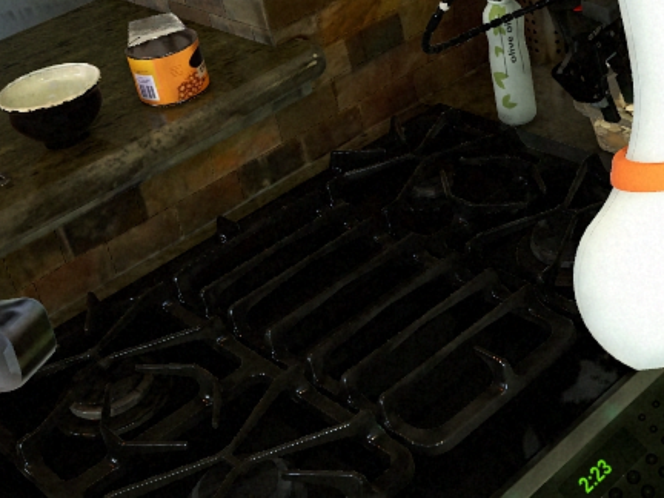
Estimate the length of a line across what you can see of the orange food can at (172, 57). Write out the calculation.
True span ~ 8.2 cm
Edge pixels: (130, 69), (201, 49)
Span in pixels = sqrt((201 - 130)**2 + (69 - 49)**2) = 74 px
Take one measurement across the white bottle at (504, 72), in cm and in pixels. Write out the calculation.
True span ~ 5.0 cm
Edge pixels: (491, 74), (529, 69)
Span in pixels = sqrt((529 - 491)**2 + (74 - 69)**2) = 38 px
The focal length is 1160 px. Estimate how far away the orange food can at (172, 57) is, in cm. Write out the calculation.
Depth = focal length * true span / span in pixels = 1160 * 8.2 / 74 = 128.5 cm
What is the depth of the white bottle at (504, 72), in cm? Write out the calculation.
Depth = focal length * true span / span in pixels = 1160 * 5.0 / 38 = 152.6 cm
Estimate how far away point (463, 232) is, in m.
1.285
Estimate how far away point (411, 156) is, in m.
1.393
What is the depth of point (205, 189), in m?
1.419
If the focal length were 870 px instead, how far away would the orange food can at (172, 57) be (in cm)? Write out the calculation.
Depth = focal length * true span / span in pixels = 870 * 8.2 / 74 = 96.4 cm
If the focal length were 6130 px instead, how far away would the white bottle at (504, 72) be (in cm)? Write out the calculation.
Depth = focal length * true span / span in pixels = 6130 * 5.0 / 38 = 806.6 cm
